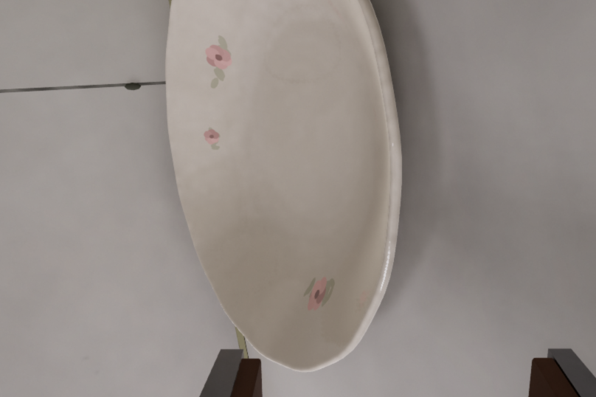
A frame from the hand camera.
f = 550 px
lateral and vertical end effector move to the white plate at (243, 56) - Left by 0.054m, then up by 0.047m
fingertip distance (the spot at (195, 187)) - 0.222m
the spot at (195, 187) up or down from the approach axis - Down
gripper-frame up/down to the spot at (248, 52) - Up by 0.049m
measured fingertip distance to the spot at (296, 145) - 0.164m
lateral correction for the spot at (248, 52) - Left by 0.052m
